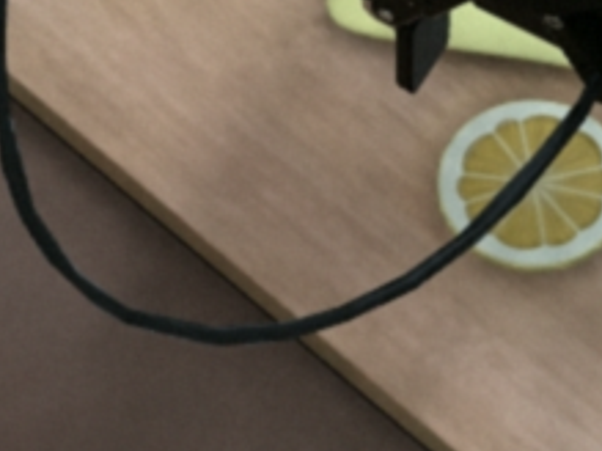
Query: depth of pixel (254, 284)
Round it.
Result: around 5 ft
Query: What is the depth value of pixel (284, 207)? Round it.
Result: around 5 ft
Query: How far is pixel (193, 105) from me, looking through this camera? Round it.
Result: around 5 ft
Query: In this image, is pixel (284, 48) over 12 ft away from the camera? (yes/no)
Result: no
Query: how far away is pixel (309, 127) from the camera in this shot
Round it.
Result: around 5 ft
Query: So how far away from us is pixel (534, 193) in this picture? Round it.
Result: around 5 ft
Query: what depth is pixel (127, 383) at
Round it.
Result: around 5 ft
